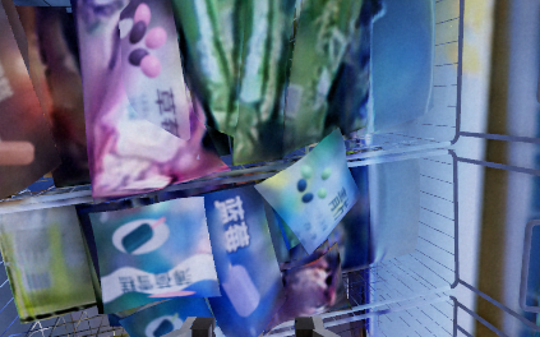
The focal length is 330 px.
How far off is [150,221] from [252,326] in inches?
5.68

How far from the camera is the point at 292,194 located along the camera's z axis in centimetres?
29.4

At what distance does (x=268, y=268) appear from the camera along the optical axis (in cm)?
31.5

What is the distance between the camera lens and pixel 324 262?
13.30 inches

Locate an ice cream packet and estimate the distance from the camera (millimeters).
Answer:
(165, 239), 280 millimeters

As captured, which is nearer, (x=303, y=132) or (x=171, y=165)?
(x=171, y=165)

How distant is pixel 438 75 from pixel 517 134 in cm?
12.3

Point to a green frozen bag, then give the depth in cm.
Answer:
(341, 36), 31.8 cm

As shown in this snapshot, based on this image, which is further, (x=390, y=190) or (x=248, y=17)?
(x=390, y=190)

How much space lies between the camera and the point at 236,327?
0.331 meters

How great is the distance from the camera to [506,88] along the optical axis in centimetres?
31.8

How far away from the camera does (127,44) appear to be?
0.884 ft

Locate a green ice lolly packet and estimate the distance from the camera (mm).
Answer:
(268,65), 307 mm

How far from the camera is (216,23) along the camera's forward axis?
0.910 feet

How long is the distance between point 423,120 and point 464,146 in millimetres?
73

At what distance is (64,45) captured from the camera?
293mm

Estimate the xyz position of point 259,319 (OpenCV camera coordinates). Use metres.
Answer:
(-0.010, 0.148, 0.321)

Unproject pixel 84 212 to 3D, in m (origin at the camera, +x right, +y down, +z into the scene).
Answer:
(-0.169, 0.040, 0.306)

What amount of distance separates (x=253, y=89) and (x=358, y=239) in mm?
241
